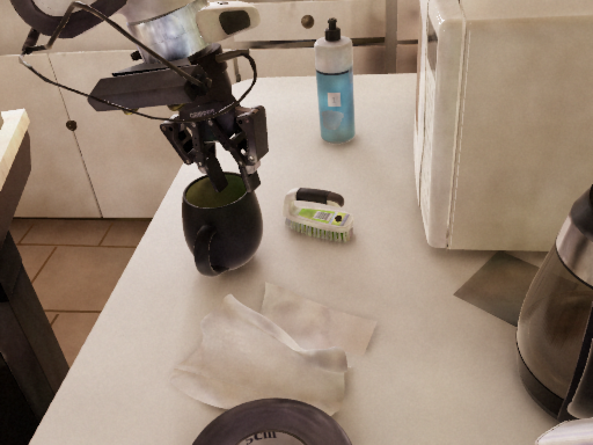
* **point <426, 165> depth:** 0.751m
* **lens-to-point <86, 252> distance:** 2.113m
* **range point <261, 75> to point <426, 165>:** 1.086m
